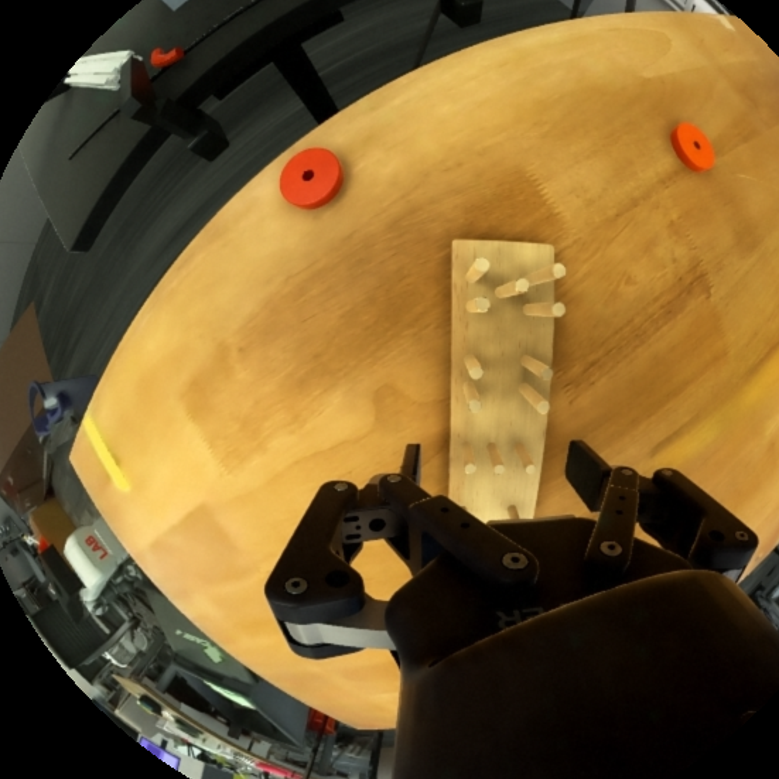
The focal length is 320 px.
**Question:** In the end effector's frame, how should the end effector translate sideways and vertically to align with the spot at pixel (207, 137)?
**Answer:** 0.207 m to the left; 0.221 m up

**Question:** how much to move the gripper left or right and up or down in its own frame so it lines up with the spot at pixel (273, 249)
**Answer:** 0.124 m to the left; 0.112 m up

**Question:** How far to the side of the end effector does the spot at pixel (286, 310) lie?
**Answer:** 0.115 m to the left

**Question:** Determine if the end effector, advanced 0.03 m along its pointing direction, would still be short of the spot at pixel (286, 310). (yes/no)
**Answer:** No

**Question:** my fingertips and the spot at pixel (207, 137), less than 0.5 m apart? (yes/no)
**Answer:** Yes

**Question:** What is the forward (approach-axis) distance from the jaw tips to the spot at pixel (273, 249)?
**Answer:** 0.015 m

